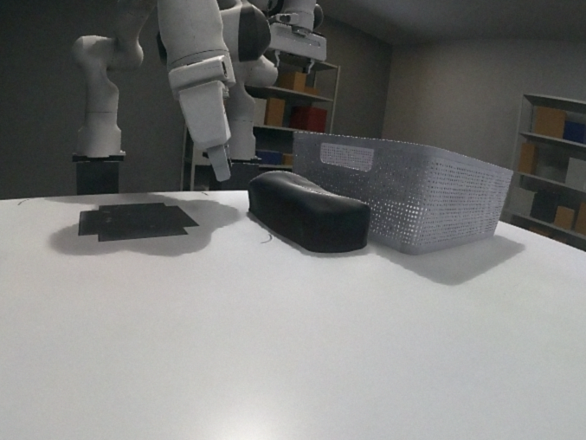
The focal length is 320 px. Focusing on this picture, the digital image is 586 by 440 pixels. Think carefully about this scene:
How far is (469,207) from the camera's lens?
0.405 m

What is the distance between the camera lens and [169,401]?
122mm

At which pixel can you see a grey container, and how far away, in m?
(466, 197), 0.390 m

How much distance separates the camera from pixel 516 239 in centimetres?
52.2

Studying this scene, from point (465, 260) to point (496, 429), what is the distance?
0.286 m

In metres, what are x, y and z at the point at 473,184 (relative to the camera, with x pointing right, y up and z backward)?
(0.251, 0.051, -0.391)

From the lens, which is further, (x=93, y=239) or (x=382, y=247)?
(x=382, y=247)

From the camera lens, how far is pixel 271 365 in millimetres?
159

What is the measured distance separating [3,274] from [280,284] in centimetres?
23.9

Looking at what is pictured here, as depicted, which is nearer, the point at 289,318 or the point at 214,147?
the point at 289,318

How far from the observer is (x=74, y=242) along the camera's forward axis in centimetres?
27.0

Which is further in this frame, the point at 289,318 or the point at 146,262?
the point at 146,262

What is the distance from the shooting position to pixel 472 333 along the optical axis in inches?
7.93

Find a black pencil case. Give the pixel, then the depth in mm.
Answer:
(313, 224), 330 mm

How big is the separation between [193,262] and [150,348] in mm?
122

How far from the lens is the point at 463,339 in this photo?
0.195 metres

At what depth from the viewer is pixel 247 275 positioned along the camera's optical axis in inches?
10.38

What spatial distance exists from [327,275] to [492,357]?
15.7 centimetres

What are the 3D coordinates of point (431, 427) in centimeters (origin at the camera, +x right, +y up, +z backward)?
(6.6, -9.9, -11.9)
